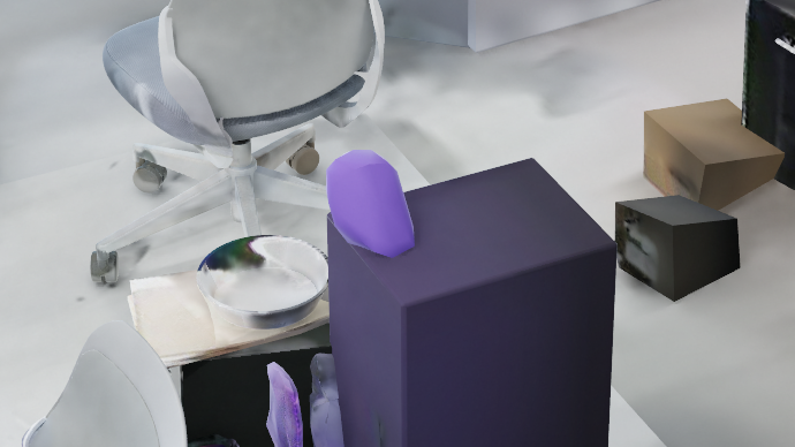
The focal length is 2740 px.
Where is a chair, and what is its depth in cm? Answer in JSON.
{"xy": [195, 77], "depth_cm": 514.4}
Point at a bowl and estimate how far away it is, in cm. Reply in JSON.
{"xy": [290, 287], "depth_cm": 453.4}
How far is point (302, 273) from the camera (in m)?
4.557
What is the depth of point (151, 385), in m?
3.801
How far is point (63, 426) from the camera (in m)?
3.992
